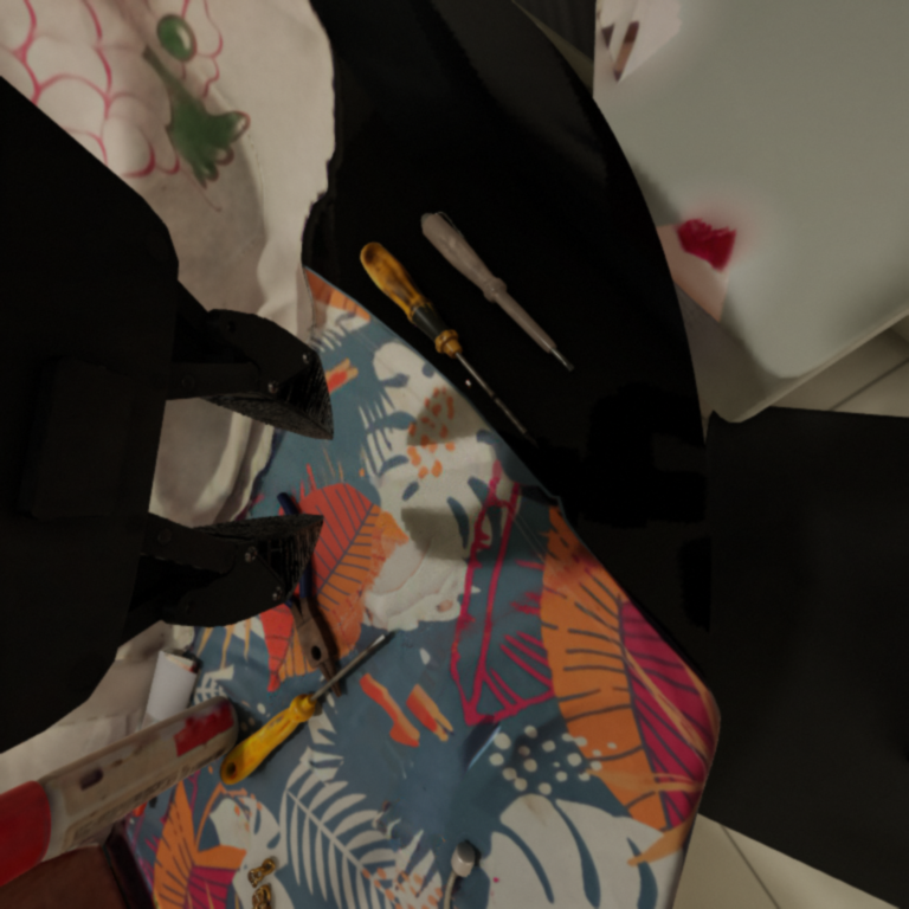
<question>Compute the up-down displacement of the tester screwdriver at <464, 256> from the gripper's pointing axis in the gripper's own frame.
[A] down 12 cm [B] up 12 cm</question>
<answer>[B]</answer>
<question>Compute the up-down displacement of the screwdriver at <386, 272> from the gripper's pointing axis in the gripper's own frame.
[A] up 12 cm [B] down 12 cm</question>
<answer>[A]</answer>
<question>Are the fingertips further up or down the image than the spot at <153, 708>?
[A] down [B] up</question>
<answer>[B]</answer>
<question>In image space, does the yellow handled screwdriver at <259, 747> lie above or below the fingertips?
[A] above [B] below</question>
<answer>[B]</answer>
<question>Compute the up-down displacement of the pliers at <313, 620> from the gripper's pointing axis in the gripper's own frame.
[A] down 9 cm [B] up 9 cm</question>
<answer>[A]</answer>
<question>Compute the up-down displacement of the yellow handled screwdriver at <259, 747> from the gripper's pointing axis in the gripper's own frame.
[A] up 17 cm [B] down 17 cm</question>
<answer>[B]</answer>
